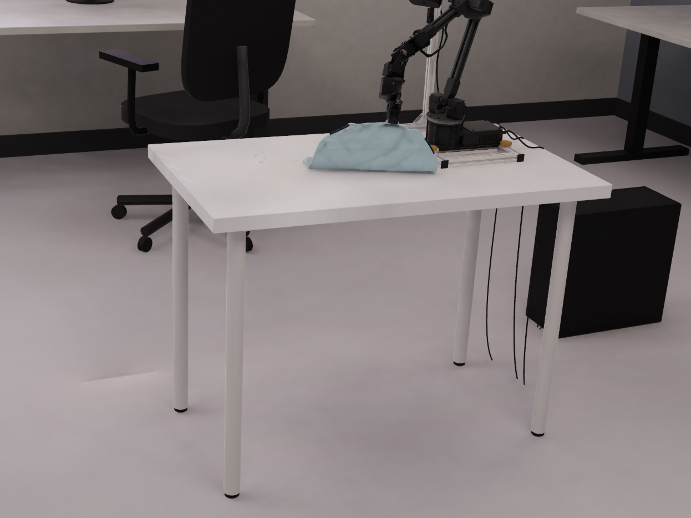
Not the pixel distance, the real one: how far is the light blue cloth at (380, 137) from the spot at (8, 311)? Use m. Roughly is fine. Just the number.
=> 1.5
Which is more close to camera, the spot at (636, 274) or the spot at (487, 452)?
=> spot at (487, 452)
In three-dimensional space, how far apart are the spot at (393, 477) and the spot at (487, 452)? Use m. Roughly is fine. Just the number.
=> 0.3
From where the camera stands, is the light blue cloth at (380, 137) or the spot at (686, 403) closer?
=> light blue cloth at (380, 137)
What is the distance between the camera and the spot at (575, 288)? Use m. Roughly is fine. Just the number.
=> 3.5
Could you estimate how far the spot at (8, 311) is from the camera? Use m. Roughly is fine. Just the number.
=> 3.6
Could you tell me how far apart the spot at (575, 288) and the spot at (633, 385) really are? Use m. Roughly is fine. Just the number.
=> 0.4
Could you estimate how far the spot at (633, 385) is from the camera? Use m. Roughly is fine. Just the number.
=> 3.3
